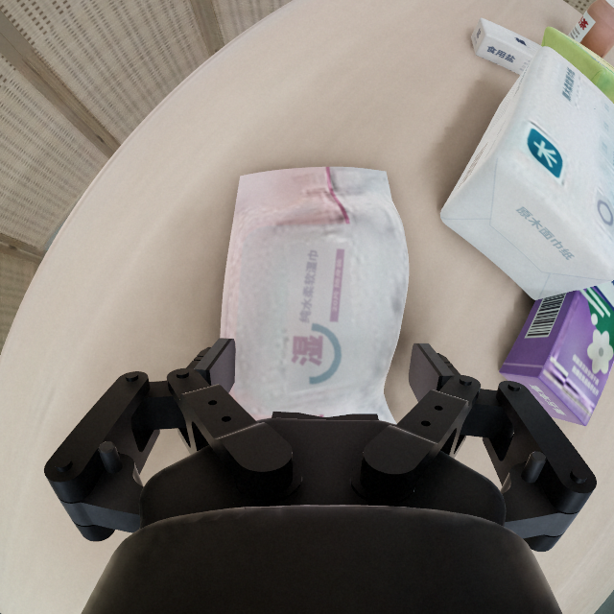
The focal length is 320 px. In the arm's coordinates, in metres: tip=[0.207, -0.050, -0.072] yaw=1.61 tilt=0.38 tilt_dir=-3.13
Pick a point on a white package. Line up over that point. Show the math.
White package: at (516, 57)
Spot straight below the gripper: (322, 353)
Gap right in the image ≈ 0.176 m
Gap up in the image ≈ 0.261 m
Image right, in the arm's axes = (cos(yaw), sin(yaw)) = (cos(1.61), sin(1.61)) = (-0.039, 0.999)
Image up, in the arm's axes = (-sin(yaw), cos(yaw)) = (-0.999, -0.039)
Move = gap right · image right + gap up · image up = 0.176 · (-0.039, 0.999) + 0.261 · (-0.999, -0.039) = (-0.268, 0.166) m
Target = tip + move = (0.207, -0.050) + (-0.268, 0.166) = (-0.061, 0.116) m
Length of the move = √((-0.268)² + 0.166²) = 0.315 m
Already lined up (within 0.02 m)? 0.315 ≥ 0.02, so no
